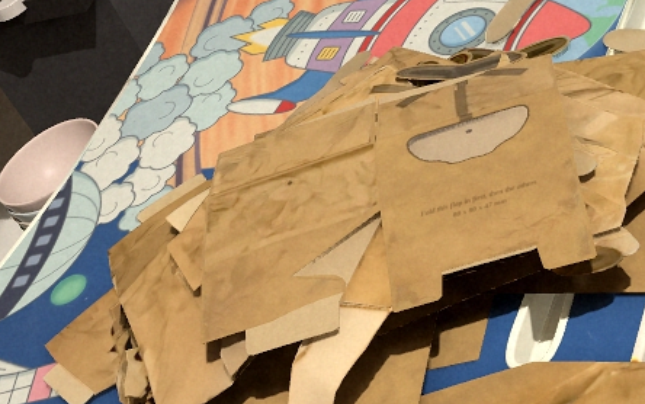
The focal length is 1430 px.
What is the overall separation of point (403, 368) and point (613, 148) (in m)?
0.123

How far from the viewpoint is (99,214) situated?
777 mm

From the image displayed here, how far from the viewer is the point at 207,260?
0.605 m

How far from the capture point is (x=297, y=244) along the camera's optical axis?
1.930 feet

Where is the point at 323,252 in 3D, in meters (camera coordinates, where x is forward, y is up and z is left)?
(0.580, -0.020, 0.000)

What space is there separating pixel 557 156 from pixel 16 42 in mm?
578

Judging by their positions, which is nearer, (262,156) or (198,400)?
(198,400)

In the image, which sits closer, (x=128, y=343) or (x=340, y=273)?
(x=340, y=273)

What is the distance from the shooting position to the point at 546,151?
573mm

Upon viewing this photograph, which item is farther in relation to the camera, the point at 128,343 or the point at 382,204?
the point at 128,343

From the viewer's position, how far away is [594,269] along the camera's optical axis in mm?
542

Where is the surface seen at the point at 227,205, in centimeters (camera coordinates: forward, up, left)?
(62.9, -0.2, 4.2)

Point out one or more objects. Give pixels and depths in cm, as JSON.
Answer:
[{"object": "flattened brown cardboard", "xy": [456, 154], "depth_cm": 59.3}]

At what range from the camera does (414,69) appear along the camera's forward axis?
26.20 inches

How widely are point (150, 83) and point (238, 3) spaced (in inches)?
3.06

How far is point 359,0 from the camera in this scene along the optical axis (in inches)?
32.47

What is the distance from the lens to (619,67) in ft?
2.205

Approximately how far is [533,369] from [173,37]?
0.414 metres
